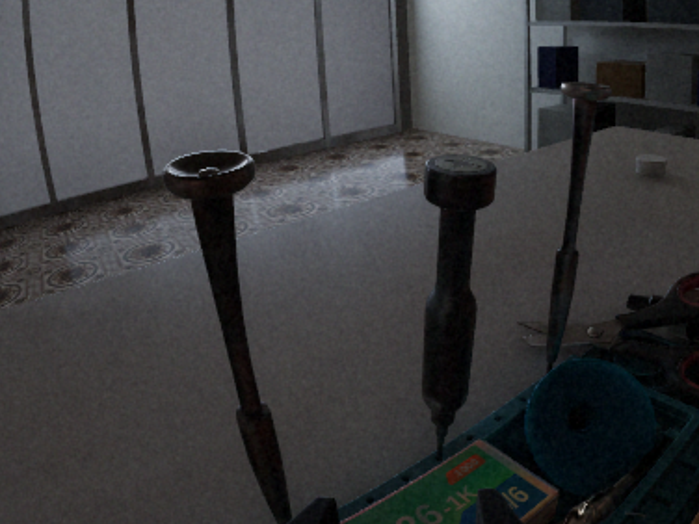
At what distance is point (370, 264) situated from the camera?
13.75 inches

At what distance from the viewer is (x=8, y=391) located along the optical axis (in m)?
0.239

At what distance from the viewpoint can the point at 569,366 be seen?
0.610ft

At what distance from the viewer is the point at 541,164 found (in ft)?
1.738

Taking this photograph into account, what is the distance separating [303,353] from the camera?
0.262 m

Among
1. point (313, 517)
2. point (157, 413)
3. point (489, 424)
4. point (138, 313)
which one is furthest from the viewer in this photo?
point (138, 313)

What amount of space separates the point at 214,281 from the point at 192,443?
0.458 ft

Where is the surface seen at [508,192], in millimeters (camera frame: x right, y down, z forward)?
(148, -64, 456)

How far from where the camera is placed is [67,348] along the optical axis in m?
0.278

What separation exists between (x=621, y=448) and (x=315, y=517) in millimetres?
139

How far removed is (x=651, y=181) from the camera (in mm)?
442

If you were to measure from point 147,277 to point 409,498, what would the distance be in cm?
27.5

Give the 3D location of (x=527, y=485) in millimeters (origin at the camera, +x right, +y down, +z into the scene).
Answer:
(53, 73, 146)

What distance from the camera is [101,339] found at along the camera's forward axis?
28.7cm

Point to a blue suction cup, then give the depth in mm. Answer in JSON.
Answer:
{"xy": [605, 433], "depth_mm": 167}

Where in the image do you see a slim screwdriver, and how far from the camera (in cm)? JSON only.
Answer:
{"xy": [566, 275], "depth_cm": 17.3}

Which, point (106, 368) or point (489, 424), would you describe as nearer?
point (489, 424)

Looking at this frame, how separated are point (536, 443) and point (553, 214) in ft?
0.891

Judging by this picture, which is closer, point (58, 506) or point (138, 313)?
point (58, 506)
